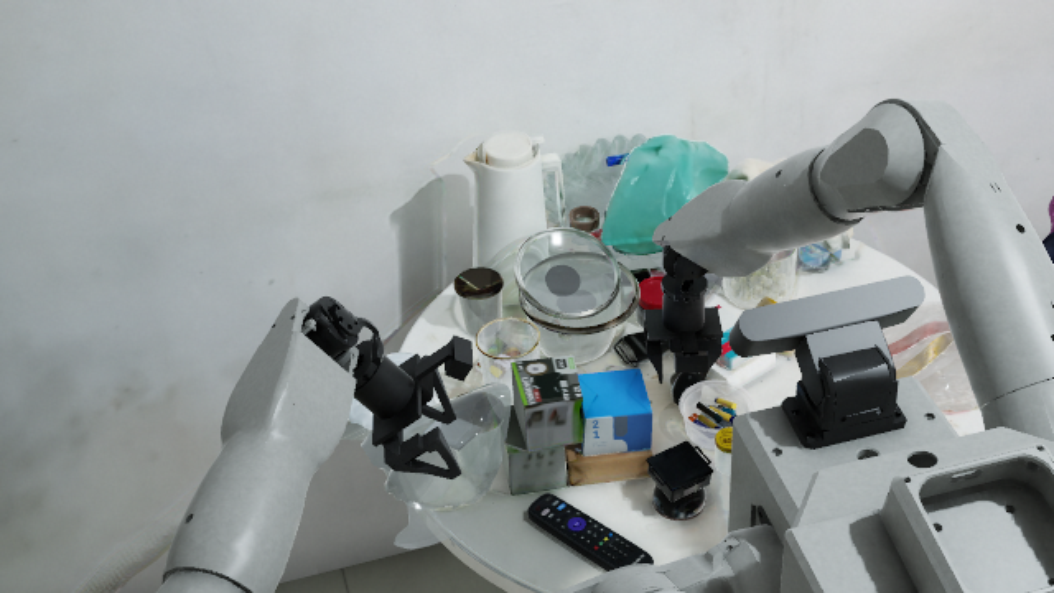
Tell me how wide the black gadget at x=682, y=471 is. [m]
0.07 meters.
I'd like to know the distance between the black remote at x=598, y=542 and the glass pot lid at x=564, y=259. [m]
0.46 meters.
Is the breadth of the glass pot lid at x=564, y=259 smaller than 0.099 meters? Reply YES or NO.
NO.
Distance of the glass pot lid at x=564, y=259 from the lens (m)?
2.05 meters.
Depth reading at the black gadget at x=682, y=471 (m)?
1.79 meters.
